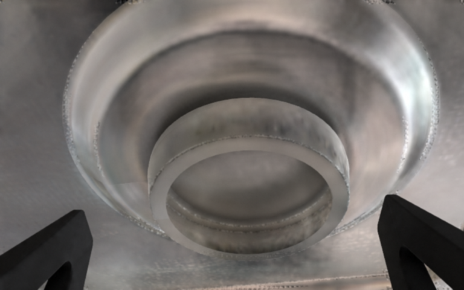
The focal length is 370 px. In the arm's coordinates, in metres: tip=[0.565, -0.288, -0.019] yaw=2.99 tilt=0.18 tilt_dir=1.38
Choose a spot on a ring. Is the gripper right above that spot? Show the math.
Ring: at (289, 236)
Going straight down, the gripper lands at: (233, 165)
Error right in the picture ≈ 0.021 m
Error up in the picture ≈ -0.030 m
Picture right, in the arm's axes = (cos(yaw), sin(yaw)) = (cos(2.99), sin(2.99)) = (-0.989, 0.151)
Picture up, in the arm's axes = (-sin(yaw), cos(yaw)) = (-0.151, -0.989)
Move = error right * picture right + error up * picture up = 0.021 * (-0.989, 0.151) + (-0.030) * (-0.151, -0.989) = (-0.016, 0.033) m
Target = tip + move = (0.565, -0.288) + (-0.016, 0.033) = (0.549, -0.255) m
Length of the move = sqrt((-0.016)^2 + 0.033^2) = 0.037 m
Lined up (within 0.02 m)? 0.037 >= 0.02, so no
